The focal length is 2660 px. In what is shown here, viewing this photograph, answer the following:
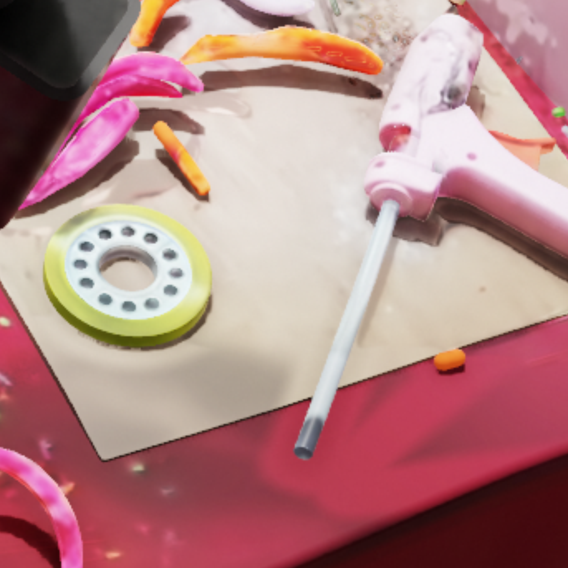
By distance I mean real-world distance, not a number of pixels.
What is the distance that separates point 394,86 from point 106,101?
12.5cm

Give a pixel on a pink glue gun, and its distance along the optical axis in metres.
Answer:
(481,176), 1.094 metres

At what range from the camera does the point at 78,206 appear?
107.0 cm

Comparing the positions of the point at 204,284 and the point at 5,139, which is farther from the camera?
the point at 204,284

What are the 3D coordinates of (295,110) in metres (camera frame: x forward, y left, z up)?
(1.130, -0.005, 0.073)

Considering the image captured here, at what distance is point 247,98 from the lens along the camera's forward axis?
1.129 meters

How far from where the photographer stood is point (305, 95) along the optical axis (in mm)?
1137

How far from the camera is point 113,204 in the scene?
1.074 metres

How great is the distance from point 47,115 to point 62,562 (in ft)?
0.897

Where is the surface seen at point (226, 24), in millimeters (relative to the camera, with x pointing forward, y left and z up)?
(1156, 25, 112)

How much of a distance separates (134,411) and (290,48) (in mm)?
200

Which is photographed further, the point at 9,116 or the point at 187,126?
the point at 187,126

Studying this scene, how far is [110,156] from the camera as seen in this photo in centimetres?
109.1

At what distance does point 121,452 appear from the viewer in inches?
39.23

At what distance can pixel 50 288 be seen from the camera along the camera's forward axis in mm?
1032

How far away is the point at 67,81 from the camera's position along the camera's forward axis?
706mm

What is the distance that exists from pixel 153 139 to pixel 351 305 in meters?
0.118

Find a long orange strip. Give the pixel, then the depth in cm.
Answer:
(345, 48), 113.6 cm
